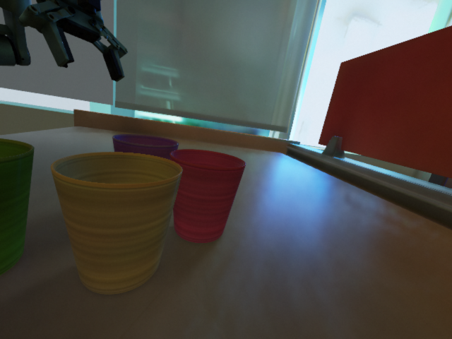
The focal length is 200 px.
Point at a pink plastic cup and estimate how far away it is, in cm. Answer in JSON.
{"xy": [192, 210], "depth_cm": 18.2}
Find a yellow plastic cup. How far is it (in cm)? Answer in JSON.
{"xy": [122, 222], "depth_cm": 11.1}
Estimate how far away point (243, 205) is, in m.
0.30
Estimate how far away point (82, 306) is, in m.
0.12
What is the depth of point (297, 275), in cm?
17.6
